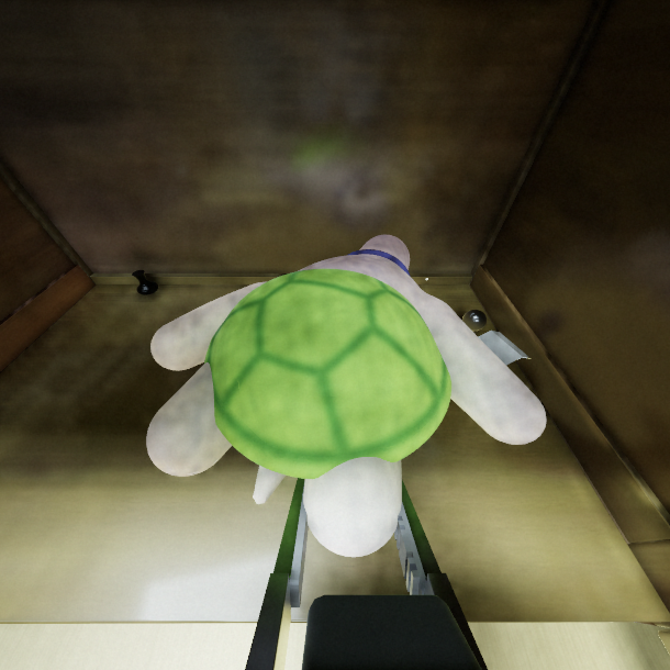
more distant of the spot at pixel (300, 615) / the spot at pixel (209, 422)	the spot at pixel (300, 615)
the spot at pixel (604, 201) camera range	191 mm
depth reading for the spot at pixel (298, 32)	201 mm
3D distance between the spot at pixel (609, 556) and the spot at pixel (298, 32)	437 mm
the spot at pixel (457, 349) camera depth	150 mm
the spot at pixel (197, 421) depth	122 mm
